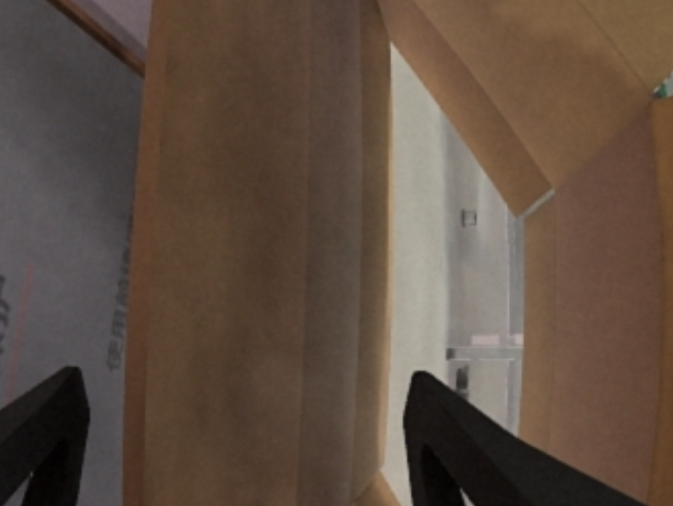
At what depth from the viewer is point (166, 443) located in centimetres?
8.7

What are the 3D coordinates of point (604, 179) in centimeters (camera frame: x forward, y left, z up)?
(24.5, -12.2, 3.1)

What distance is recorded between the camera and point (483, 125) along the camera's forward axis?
0.404 metres

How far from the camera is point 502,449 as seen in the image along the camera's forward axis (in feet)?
0.259

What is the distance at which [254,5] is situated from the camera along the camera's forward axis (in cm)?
13.0

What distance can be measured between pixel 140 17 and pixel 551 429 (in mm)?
315

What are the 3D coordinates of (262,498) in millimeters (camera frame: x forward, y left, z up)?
(145, 18, -65)

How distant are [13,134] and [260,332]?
8.0 centimetres

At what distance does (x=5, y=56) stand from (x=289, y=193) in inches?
3.45

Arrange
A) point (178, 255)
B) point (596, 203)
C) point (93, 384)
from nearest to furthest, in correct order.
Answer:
point (178, 255)
point (93, 384)
point (596, 203)

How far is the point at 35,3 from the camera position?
0.434 feet

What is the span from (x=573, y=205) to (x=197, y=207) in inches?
10.07

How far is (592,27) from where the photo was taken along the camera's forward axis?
0.189m

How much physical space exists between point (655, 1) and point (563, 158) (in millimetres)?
163

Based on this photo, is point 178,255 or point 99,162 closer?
point 178,255

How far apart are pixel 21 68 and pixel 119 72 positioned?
41 millimetres

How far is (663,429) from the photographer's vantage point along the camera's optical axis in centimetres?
16.7

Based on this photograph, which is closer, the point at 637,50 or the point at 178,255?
the point at 178,255

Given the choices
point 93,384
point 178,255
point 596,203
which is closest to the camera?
point 178,255

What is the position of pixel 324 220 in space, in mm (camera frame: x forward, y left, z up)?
(228, 5, 13)

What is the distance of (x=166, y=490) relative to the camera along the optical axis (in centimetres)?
8.6

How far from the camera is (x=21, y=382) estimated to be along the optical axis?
13.0cm
